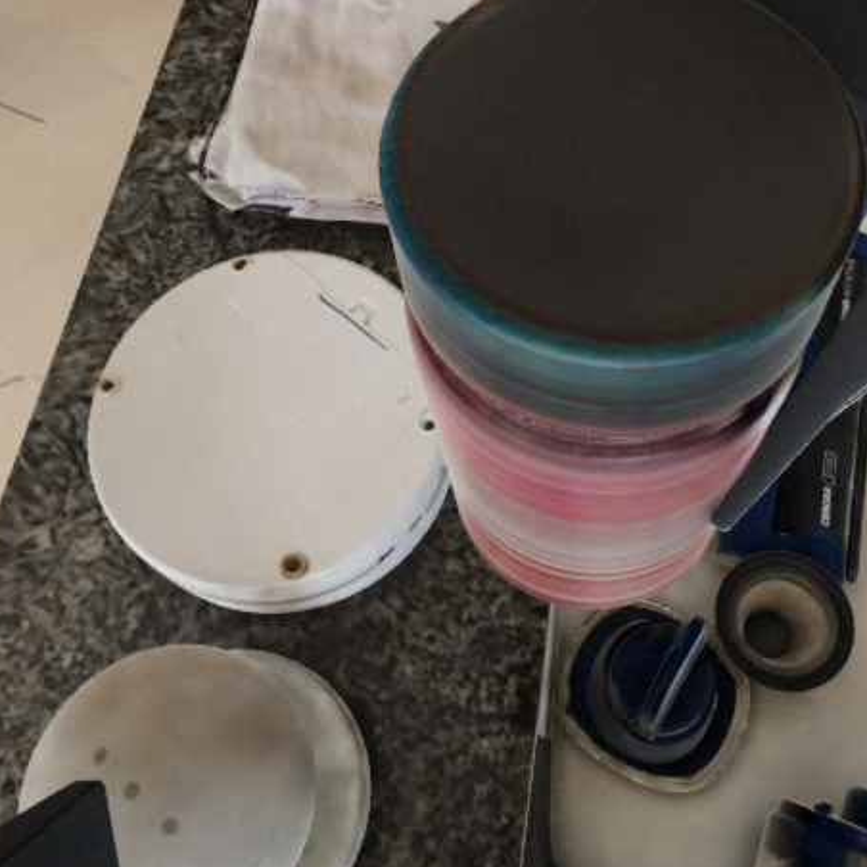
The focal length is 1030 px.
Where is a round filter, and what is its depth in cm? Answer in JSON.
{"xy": [768, 616], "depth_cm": 57.7}
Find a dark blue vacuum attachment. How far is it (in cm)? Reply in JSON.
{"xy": [628, 678], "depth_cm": 50.2}
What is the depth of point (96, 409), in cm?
43.8
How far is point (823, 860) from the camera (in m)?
0.442
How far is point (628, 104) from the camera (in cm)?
13.7
